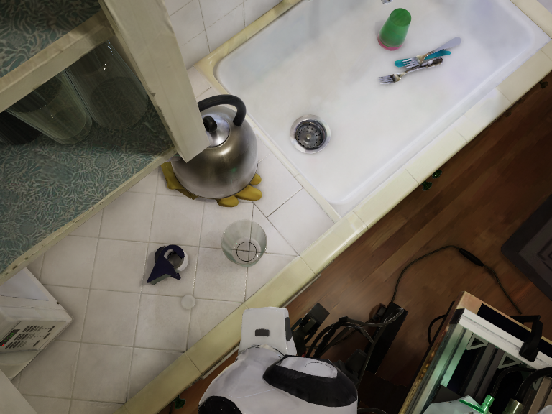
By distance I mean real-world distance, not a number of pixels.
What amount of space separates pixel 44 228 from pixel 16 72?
0.327 metres

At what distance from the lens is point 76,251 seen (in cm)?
101.3

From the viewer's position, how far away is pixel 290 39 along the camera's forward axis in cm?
126.1

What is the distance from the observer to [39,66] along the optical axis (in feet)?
1.265

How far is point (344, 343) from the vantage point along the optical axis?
1855 mm

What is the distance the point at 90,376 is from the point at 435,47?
1.220 meters

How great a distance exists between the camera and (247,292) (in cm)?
100.0

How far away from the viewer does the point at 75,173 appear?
676mm

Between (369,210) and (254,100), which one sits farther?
(254,100)

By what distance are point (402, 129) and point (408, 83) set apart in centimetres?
14.3

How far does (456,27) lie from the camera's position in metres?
1.361

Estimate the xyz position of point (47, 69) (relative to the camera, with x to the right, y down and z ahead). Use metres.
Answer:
(-0.191, -0.115, 0.394)

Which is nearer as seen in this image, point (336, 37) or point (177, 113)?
point (177, 113)

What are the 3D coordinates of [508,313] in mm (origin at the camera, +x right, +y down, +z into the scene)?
(937, 427, 1898)

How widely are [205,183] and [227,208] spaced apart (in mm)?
109

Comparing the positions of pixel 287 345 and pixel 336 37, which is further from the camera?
pixel 336 37

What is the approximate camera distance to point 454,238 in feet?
6.454
